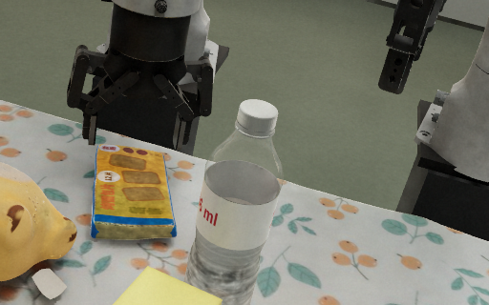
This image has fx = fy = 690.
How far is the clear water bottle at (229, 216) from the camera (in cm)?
58.0
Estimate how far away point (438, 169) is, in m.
0.971
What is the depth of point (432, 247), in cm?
80.4
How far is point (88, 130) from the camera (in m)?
0.717
